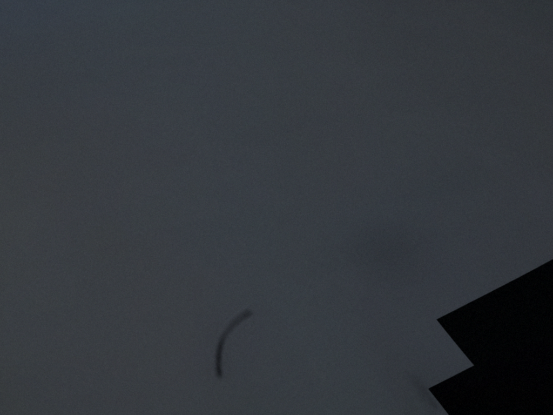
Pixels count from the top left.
Estimate how far from the lens the surface at (36,322) is. I need it in m. Answer: The camera is separated from the surface at (36,322) by 0.302 meters.
What's the camera's distance to the surface at (466,161)? I need it in m. Answer: Relative to the camera, the surface at (466,161) sits at a depth of 0.353 meters.
Please determine whether the surface at (61,254) is closer to the camera than the surface at (476,353). (yes/no) Answer: no
